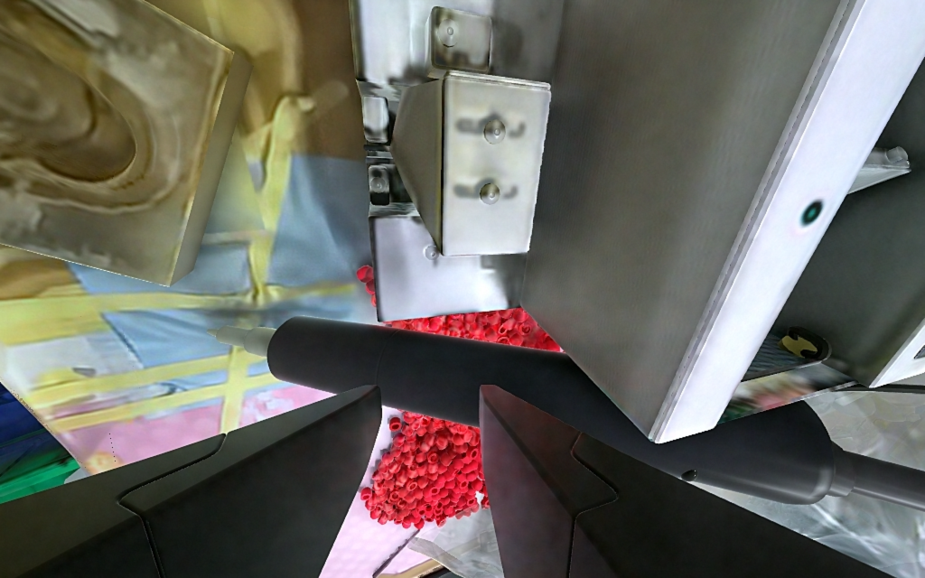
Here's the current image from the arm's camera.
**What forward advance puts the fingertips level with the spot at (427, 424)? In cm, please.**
Approx. 13.0 centimeters.

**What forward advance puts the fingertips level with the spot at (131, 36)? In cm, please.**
Approx. 4.5 centimeters.

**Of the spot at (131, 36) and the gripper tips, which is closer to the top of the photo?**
The spot at (131, 36) is closer to the top edge than the gripper tips.

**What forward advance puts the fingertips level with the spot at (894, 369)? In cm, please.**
Approx. 0.8 centimeters.

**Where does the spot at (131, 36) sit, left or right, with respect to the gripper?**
Left.

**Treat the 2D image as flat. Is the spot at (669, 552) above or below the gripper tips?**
In the 2D image, the spot at (669, 552) is below the gripper tips.

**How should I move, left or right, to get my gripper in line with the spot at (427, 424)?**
Left!

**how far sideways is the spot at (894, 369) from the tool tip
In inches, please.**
Looks like 5.3 inches right.

